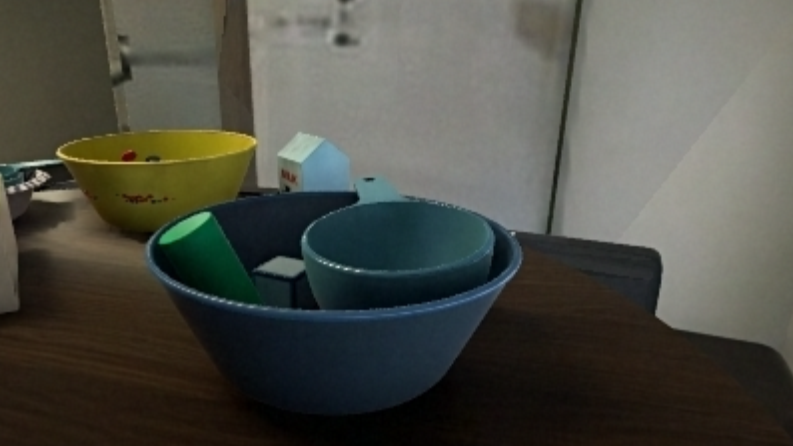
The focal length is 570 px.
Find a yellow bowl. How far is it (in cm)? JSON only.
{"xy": [220, 171], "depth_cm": 48.1}
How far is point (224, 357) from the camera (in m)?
0.241
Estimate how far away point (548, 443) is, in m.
0.237
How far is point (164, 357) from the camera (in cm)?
30.4
